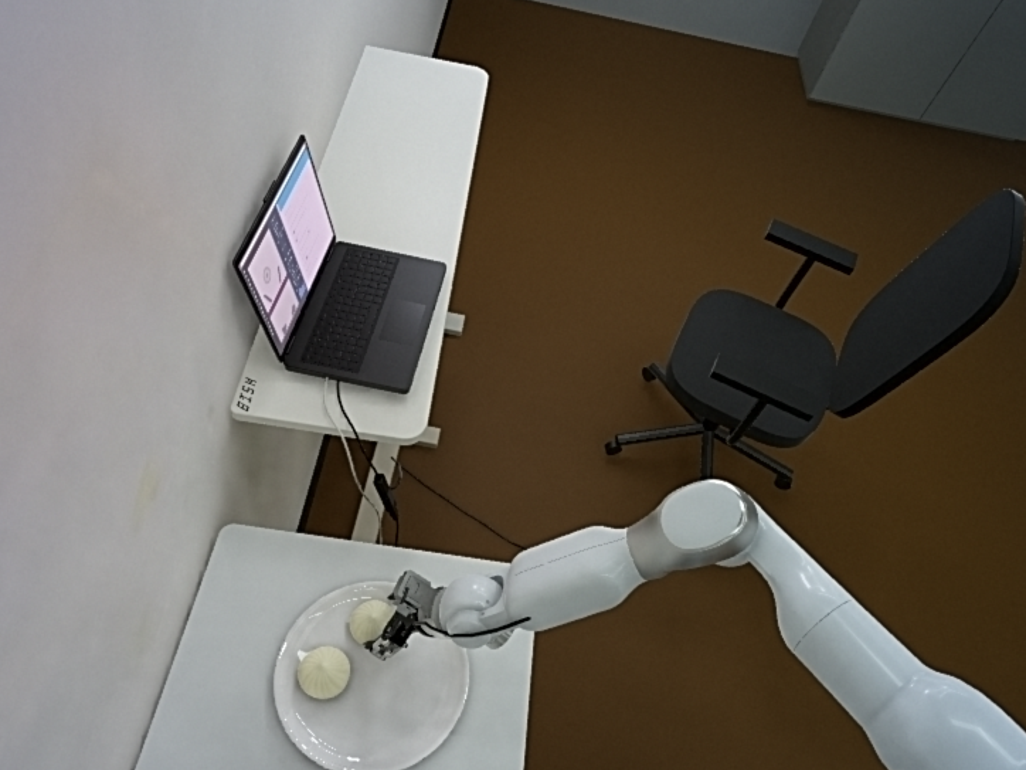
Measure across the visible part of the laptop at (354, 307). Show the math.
Real size ≈ 37.5 cm
Edge pixels: (255, 217), (417, 364)
Size in pixels = √((417 − 255)² + (364 − 217)²) = 219 px
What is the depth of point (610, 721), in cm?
197.1
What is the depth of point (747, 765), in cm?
196.4
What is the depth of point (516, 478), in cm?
232.5
